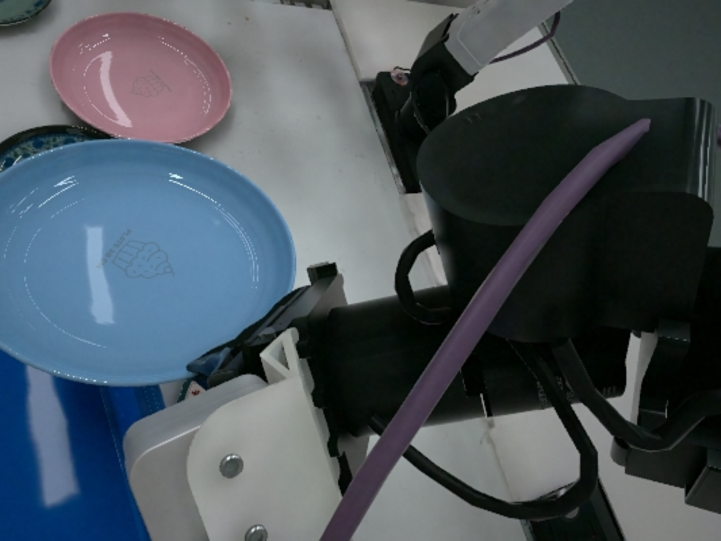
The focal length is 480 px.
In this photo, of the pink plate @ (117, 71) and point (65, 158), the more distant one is the pink plate @ (117, 71).
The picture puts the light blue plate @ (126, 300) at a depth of 297 millimetres.
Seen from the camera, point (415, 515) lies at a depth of 496 millimetres.
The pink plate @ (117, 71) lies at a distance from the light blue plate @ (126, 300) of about 404 millimetres.
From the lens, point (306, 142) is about 645 millimetres away.
